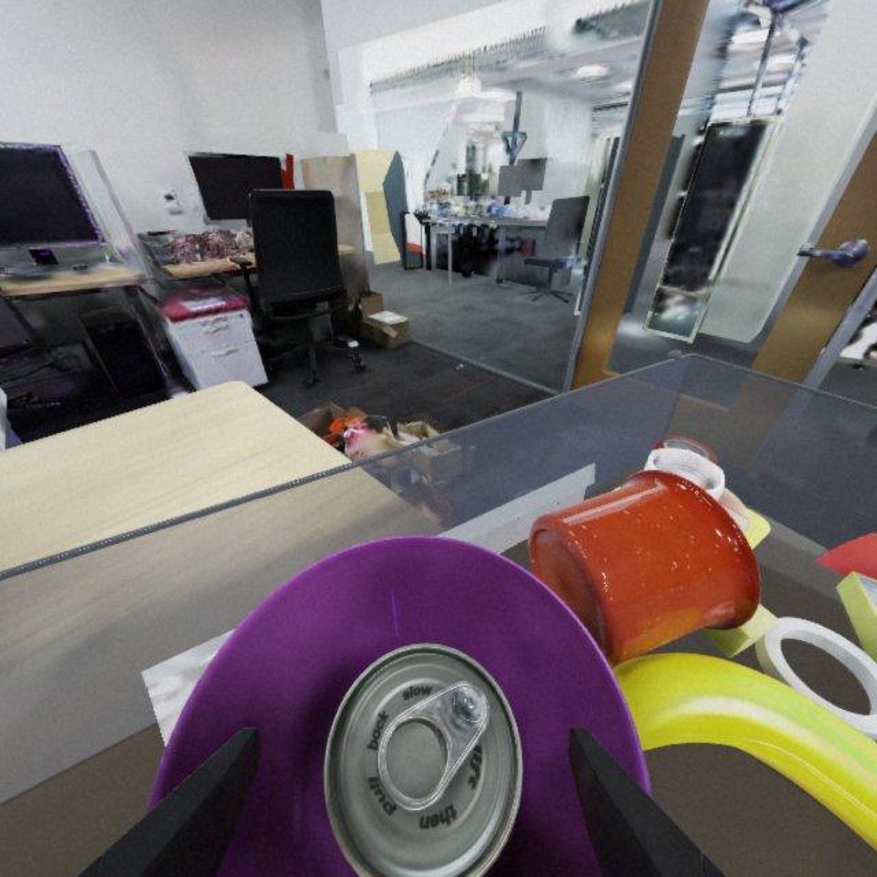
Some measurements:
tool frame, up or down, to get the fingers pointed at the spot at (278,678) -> down
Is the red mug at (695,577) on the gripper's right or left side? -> right
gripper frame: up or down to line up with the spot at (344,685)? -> down
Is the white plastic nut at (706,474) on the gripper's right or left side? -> right
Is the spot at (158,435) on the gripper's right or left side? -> left
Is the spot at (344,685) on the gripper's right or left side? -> left
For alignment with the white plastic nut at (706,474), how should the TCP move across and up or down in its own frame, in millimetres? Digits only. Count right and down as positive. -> [232, -29]
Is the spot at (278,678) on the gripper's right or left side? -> left
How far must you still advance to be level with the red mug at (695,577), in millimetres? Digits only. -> 70
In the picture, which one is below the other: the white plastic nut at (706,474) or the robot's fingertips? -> the robot's fingertips
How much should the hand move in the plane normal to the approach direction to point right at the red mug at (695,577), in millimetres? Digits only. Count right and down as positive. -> [127, -12]
